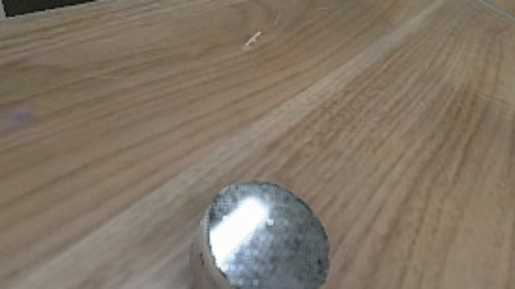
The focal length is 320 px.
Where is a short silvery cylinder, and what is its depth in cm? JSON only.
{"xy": [246, 256], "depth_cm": 7.7}
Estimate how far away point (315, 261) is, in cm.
8.1
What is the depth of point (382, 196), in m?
0.130
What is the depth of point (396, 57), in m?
0.218
